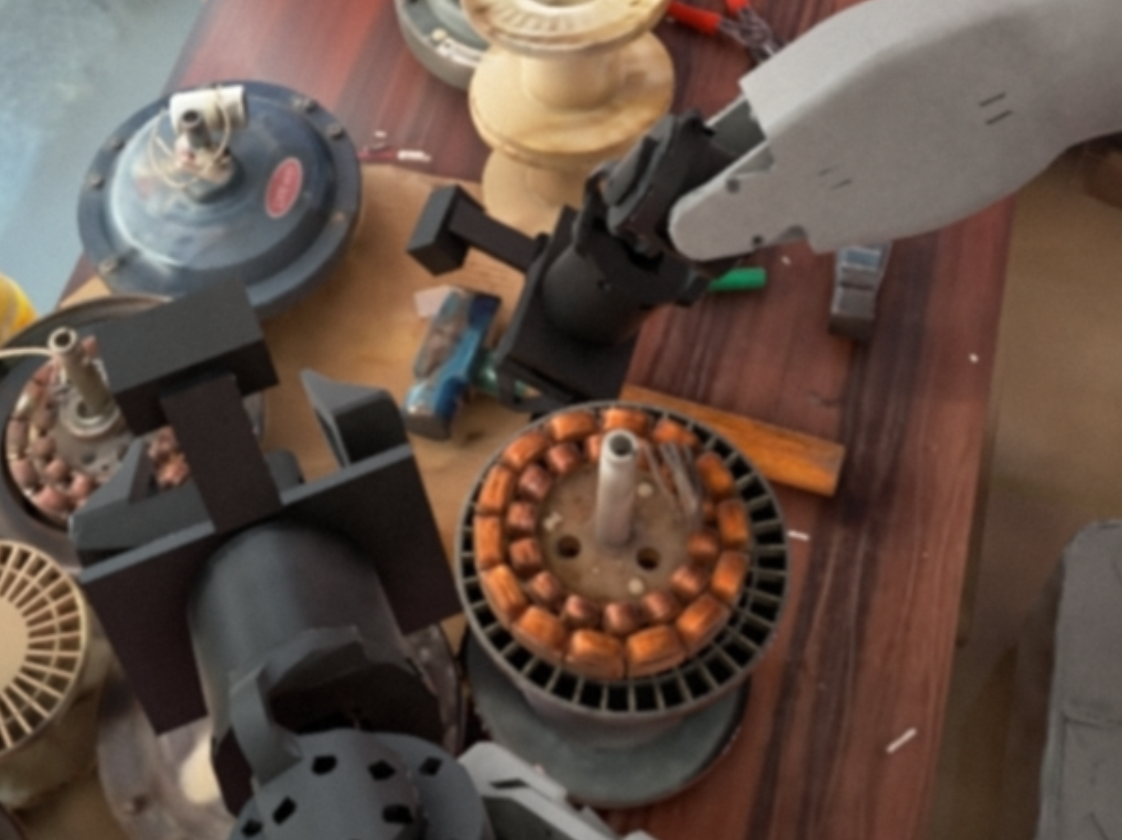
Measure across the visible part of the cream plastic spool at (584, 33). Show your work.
Real span: about 9.7 cm
Edge pixels: (477, 33), (649, 33)
Apparent span = 649 - 477 = 172 px
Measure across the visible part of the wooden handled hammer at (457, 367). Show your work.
Real span: about 10.0 cm
Edge pixels: (438, 441), (479, 291)
Apparent span = sqrt((479 - 438)^2 + (441 - 291)^2) = 156 px
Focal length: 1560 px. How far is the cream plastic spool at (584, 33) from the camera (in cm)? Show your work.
Depth = focal length * real span / apparent span = 1560 * 9.7 / 172 = 88.0 cm
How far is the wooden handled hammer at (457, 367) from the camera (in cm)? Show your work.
Depth = focal length * real span / apparent span = 1560 * 10.0 / 156 = 100.0 cm
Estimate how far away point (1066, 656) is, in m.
1.35
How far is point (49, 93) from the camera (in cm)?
227.2
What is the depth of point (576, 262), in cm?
81.0
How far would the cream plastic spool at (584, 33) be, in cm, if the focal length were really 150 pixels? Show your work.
Depth = focal length * real span / apparent span = 150 * 9.7 / 172 = 8.5 cm
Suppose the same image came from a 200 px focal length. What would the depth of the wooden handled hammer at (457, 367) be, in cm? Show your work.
Depth = focal length * real span / apparent span = 200 * 10.0 / 156 = 12.8 cm
